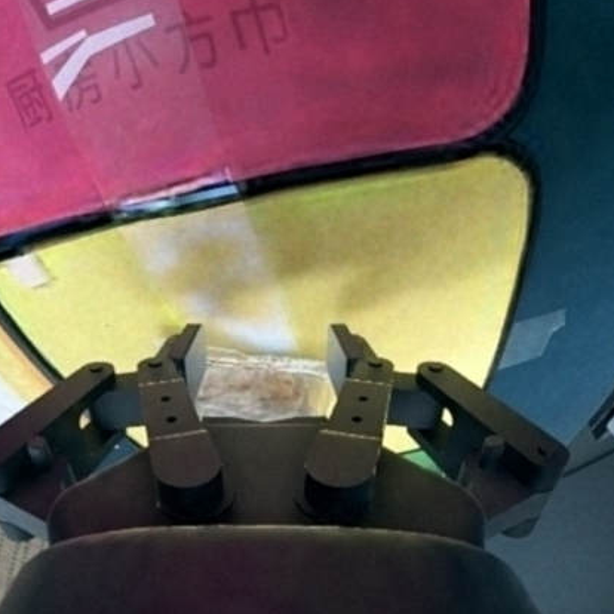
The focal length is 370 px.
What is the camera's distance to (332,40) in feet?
0.308

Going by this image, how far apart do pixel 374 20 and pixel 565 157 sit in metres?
0.107

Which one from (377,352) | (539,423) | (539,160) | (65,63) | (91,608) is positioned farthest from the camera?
(539,423)

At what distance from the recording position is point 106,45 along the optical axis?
0.277 feet

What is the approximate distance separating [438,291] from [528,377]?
162 mm

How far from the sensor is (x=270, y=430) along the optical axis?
8.3cm

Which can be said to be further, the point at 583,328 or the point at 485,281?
the point at 583,328

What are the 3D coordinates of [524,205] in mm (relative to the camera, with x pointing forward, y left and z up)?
(144, -99, 43)

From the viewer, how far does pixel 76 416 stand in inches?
3.27

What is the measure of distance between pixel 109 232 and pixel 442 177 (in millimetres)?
137

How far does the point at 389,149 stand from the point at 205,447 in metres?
0.112

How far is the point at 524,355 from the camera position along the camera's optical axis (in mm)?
240

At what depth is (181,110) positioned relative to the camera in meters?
0.106

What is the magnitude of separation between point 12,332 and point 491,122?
27.4 cm

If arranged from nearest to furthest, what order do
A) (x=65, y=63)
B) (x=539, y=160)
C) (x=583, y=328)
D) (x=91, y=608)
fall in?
(x=91, y=608)
(x=65, y=63)
(x=539, y=160)
(x=583, y=328)

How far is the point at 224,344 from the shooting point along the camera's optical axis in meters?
0.192

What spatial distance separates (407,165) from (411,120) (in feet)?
0.057

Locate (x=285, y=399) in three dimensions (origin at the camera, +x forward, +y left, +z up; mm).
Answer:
(179, 10, -46)

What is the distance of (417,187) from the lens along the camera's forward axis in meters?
0.135

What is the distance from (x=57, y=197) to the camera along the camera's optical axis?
0.400 ft

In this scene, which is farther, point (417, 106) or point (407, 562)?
point (417, 106)

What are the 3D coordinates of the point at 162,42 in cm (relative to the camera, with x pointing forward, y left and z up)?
(8.8, 4.5, 8.1)

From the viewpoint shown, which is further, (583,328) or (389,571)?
(583,328)
